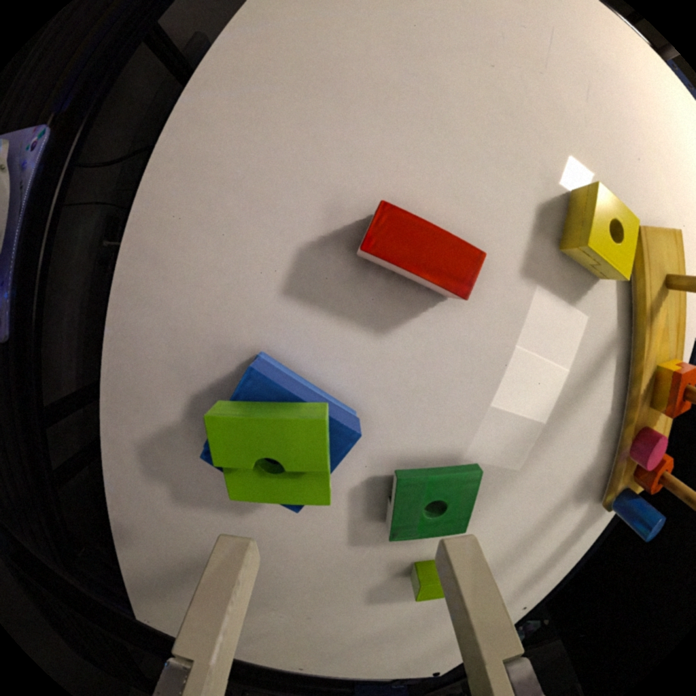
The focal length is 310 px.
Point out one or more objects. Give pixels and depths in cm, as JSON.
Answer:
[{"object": "dark green square block", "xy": [423, 510], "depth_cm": 18.2}, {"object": "light green block", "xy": [305, 462], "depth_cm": 13.8}, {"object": "wooden stand", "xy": [663, 298], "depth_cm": 15.6}, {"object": "orange block", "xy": [690, 373], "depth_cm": 13.9}, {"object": "yellow block", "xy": [618, 225], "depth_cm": 13.7}, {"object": "blue square block", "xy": [260, 375], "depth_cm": 14.9}]

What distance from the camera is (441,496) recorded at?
0.180 metres

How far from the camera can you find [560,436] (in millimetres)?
198

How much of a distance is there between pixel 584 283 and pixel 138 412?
340mm

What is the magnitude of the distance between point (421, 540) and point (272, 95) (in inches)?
13.54

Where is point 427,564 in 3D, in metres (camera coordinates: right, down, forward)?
(0.069, 0.190, 0.215)

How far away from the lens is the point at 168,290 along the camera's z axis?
0.168m

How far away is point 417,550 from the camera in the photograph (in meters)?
0.217

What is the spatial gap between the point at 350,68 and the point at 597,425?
33.4 centimetres

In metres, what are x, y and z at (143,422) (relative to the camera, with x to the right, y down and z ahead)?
(-0.151, 0.055, 0.186)

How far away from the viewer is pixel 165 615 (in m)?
0.251

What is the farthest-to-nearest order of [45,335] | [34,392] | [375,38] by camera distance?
[45,335] → [34,392] → [375,38]

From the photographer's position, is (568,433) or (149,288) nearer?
(149,288)

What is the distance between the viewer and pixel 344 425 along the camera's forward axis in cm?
15.5

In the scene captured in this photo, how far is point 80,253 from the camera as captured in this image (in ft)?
2.511

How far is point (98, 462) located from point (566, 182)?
185.0 centimetres

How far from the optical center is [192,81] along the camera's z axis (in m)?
0.136

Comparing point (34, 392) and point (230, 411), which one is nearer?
point (230, 411)
